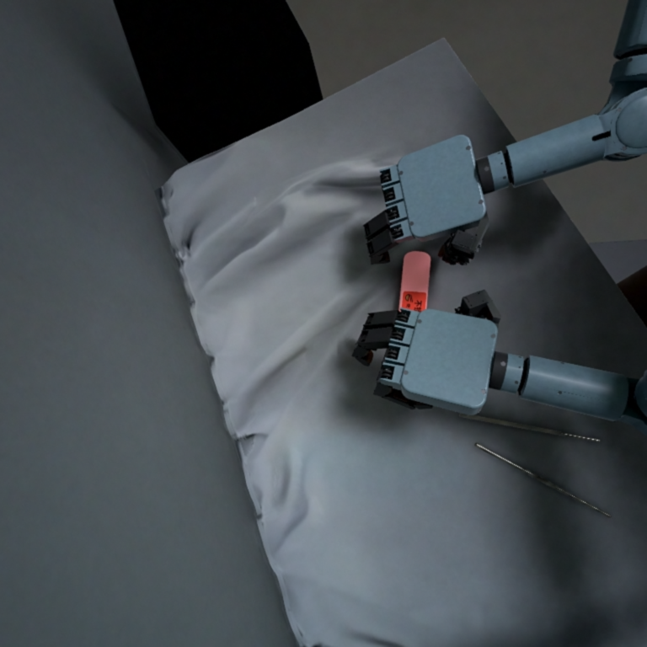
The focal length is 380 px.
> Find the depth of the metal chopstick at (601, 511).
49.4 cm
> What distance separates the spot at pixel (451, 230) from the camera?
47.2 cm
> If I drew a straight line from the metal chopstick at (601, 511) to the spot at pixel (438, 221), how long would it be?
42.8 cm
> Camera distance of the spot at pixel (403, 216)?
48.9 cm
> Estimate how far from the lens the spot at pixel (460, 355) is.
42.6 cm
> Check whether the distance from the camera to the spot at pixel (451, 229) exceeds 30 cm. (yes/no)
yes
